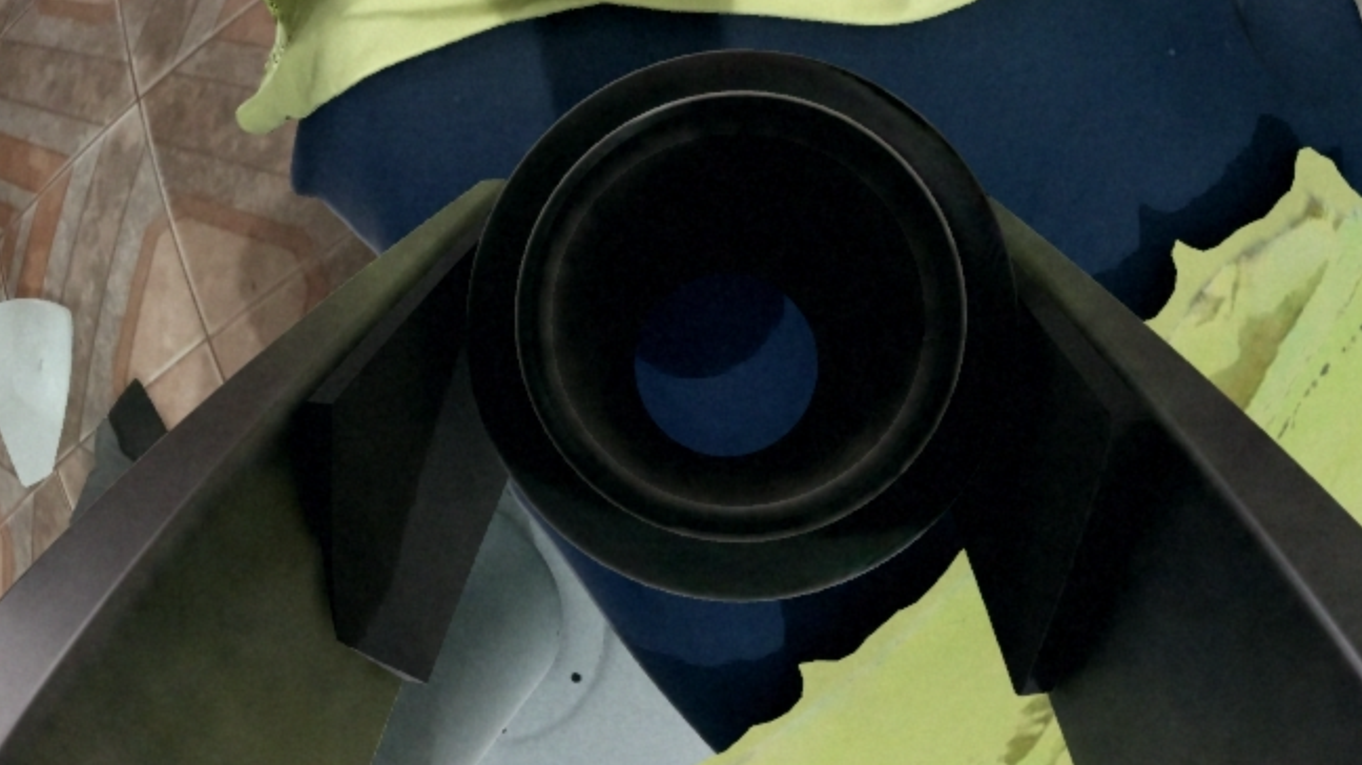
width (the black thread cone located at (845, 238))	4.4 cm
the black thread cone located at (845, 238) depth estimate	8.4 cm
